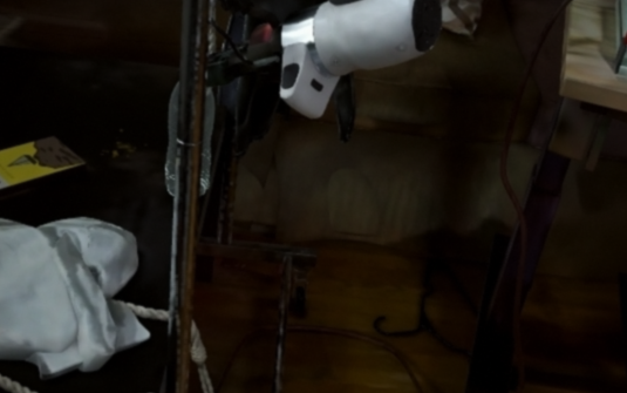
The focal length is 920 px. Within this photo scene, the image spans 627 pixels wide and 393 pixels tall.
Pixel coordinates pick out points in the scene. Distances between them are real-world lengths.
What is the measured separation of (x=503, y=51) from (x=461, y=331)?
602 millimetres

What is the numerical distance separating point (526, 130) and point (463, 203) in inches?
8.64

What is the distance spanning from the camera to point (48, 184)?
129.7 centimetres

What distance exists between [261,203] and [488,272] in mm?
503

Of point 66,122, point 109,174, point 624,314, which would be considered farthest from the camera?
point 624,314

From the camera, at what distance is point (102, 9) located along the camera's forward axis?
72.06 inches

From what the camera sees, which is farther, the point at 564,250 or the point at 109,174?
the point at 564,250

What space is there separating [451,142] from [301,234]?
0.387m

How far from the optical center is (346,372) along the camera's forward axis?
5.609ft

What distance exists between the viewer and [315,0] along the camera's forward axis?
1.480 meters

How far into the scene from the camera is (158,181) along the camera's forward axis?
134.1 centimetres

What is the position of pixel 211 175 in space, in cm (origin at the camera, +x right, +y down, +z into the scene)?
(-15.5, -3.2, 139.4)

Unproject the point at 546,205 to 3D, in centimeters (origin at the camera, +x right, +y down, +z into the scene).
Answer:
(38.1, 1.5, 150.0)

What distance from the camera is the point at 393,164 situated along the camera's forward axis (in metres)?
1.918

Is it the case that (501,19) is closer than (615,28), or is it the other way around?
(615,28)

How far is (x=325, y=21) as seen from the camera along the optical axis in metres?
1.052

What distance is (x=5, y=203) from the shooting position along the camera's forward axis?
1246 mm
